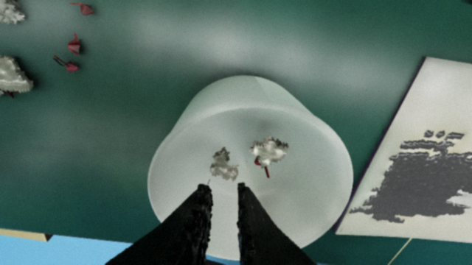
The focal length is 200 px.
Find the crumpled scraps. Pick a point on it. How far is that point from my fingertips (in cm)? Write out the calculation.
Where the fingertips would meet: at (224, 196), depth ≈ 9.0 cm
Crumpled scraps: at (265, 149), depth ≈ 10.3 cm
Ahead = object depth − fingertip depth = 10.3 − 9.0 = 1.3 cm
Right of the fingertips ≈ 2.0 cm
Down from the fingertips ≈ -2.0 cm
Total distance = √(ahead² + right² + down²) = √(1.3² + 2.0² + (-2.0)²) = 3.1 cm
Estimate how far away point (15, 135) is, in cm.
14.4
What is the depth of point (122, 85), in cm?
12.9
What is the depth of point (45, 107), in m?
0.135
